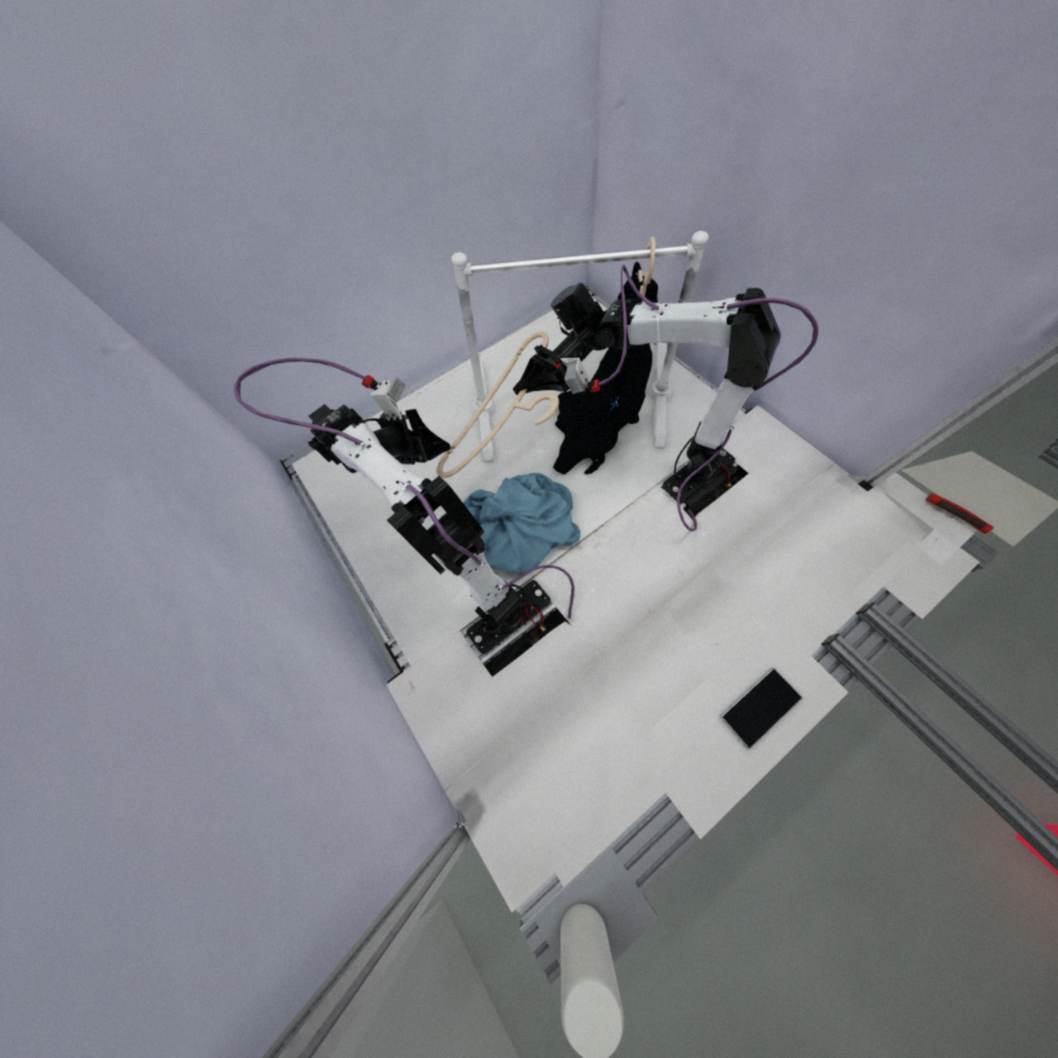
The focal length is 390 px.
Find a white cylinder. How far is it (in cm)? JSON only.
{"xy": [588, 1019], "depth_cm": 49.8}
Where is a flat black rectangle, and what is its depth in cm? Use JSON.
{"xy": [751, 724], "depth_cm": 79.0}
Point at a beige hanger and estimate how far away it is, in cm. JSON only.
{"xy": [554, 399], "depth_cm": 77.4}
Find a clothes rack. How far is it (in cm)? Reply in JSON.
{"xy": [457, 262], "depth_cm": 77.8}
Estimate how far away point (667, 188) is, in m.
0.96
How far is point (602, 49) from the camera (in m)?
0.90
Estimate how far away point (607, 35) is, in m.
0.87
